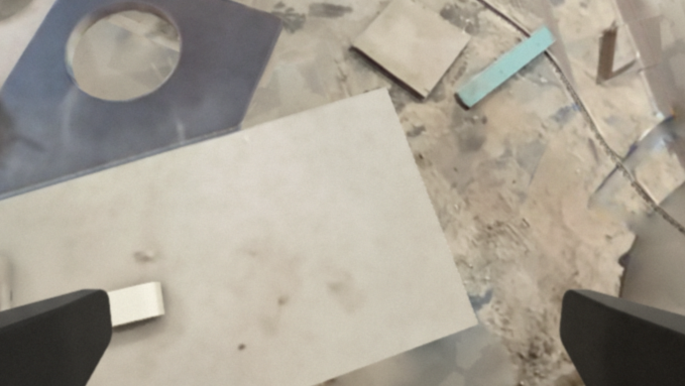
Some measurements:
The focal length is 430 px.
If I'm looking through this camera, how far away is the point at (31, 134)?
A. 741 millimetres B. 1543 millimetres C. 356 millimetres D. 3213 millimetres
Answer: C
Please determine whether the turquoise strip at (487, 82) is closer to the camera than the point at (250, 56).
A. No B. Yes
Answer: A
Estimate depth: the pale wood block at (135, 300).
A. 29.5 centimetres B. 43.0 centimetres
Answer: A
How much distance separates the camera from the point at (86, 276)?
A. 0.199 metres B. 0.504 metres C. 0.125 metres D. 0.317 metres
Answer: D
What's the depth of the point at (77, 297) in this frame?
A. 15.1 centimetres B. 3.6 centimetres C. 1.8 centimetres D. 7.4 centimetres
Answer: D
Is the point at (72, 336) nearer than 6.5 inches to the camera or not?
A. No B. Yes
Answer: B
